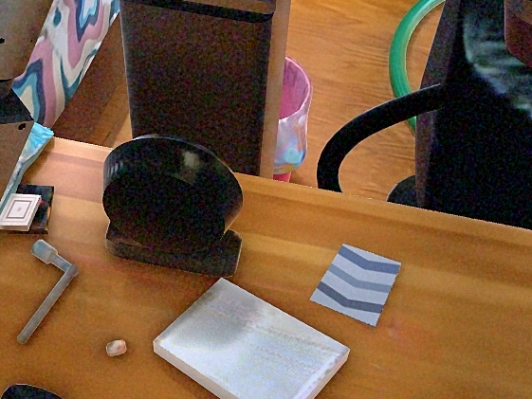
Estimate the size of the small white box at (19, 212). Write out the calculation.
Actual size: about 2.9 cm
Edge pixels: (4, 206), (33, 218)
Apparent size = sqrt((33 - 4)^2 + (218 - 206)^2) = 31 px
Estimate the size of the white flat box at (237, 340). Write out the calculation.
Actual size: about 11.7 cm
Edge pixels: (189, 306), (316, 396)
Apparent size = sqrt((316 - 189)^2 + (396 - 306)^2) = 156 px
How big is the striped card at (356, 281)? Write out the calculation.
Actual size: about 5.4 cm
Edge pixels: (327, 269), (388, 295)
Apparent size = sqrt((388 - 327)^2 + (295 - 269)^2) = 66 px
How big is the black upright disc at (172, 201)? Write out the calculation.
Actual size: about 10.5 cm
Edge pixels: (102, 190), (239, 213)
Apparent size = sqrt((239 - 102)^2 + (213 - 190)^2) = 139 px
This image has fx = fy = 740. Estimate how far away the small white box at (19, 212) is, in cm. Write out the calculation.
Distance from the camera = focal length * actual size / apparent size = 740 * 2.9 / 31 = 69.2 cm
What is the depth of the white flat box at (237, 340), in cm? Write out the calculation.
Distance from the camera = focal length * actual size / apparent size = 740 * 11.7 / 156 = 55.5 cm
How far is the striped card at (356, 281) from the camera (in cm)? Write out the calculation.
Distance from the camera = focal length * actual size / apparent size = 740 * 5.4 / 66 = 60.5 cm
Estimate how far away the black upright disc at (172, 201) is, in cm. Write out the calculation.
Distance from the camera = focal length * actual size / apparent size = 740 * 10.5 / 139 = 55.9 cm
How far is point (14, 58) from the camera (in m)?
0.426
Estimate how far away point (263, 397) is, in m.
0.522
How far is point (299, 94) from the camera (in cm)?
147.4
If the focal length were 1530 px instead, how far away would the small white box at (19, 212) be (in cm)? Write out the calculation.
Distance from the camera = focal length * actual size / apparent size = 1530 * 2.9 / 31 = 143.1 cm
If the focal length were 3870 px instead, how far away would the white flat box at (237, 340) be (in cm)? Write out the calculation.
Distance from the camera = focal length * actual size / apparent size = 3870 * 11.7 / 156 = 290.2 cm
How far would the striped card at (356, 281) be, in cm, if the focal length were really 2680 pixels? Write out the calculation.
Distance from the camera = focal length * actual size / apparent size = 2680 * 5.4 / 66 = 219.3 cm
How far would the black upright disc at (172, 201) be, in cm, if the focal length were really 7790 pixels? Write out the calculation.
Distance from the camera = focal length * actual size / apparent size = 7790 * 10.5 / 139 = 588.5 cm
